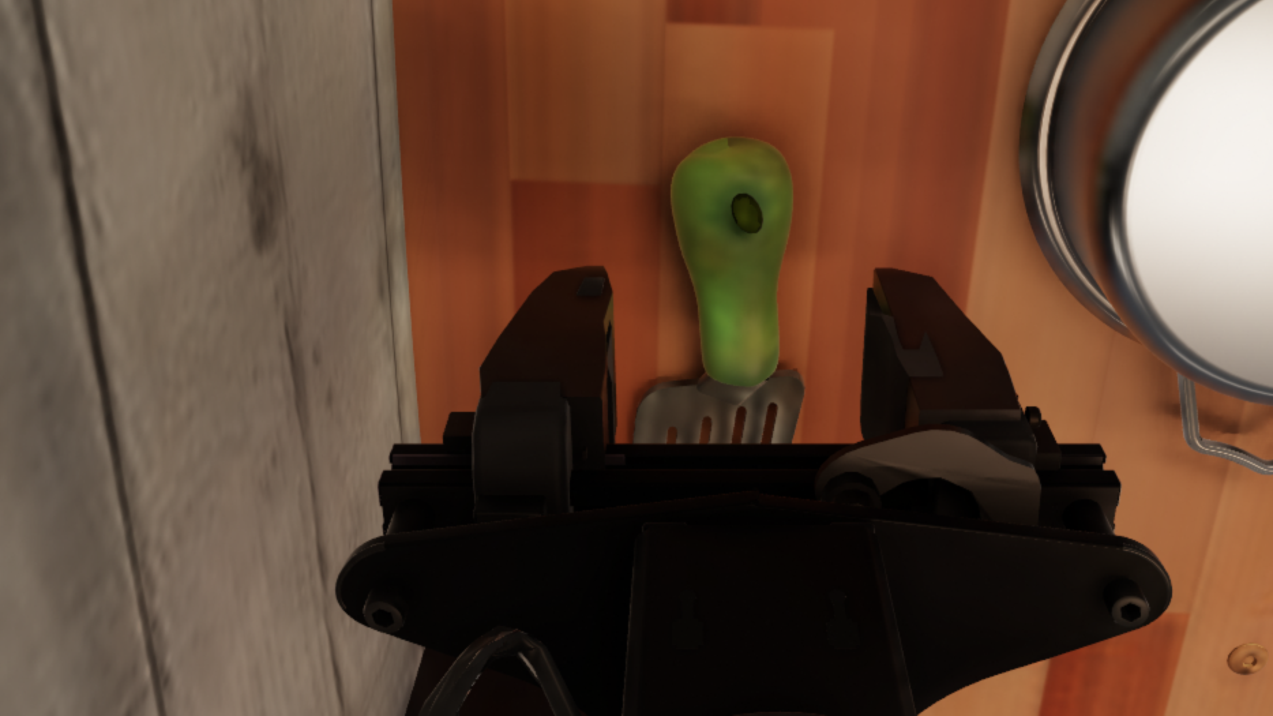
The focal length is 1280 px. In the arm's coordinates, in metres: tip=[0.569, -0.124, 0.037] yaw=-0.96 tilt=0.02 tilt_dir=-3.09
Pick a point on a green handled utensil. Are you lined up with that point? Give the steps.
Green handled utensil: at (747, 228)
Where the gripper would land: (736, 307)
Offset right in the picture ≈ 0.002 m
Offset up in the picture ≈ 0.017 m
Picture right, in the arm's axes = (cos(yaw), sin(yaw)) = (cos(-0.96), sin(-0.96)) = (0.574, -0.819)
Picture up, in the arm's axes = (-sin(yaw), cos(yaw)) = (0.819, 0.574)
Move = offset right × picture right + offset up × picture up = 0.002 × (0.574, -0.819) + 0.017 × (0.819, 0.574) = (0.015, 0.008) m
Goal = tip + move = (0.569, -0.124) + (0.015, 0.008) = (0.584, -0.116) m
Length of the move = √(0.015² + 0.008²) = 0.017 m
Lined up (within 0.02 m)? 0.017 < 0.02, so yes
